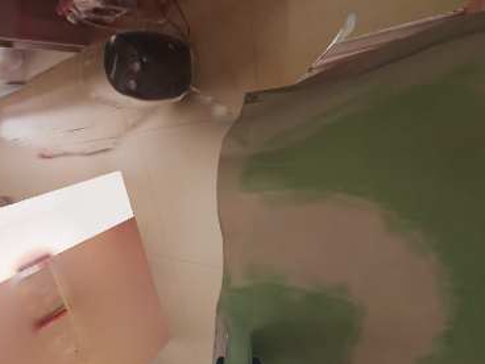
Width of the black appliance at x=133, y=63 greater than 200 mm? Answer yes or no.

Yes.

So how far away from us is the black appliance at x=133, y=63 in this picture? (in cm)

98.2

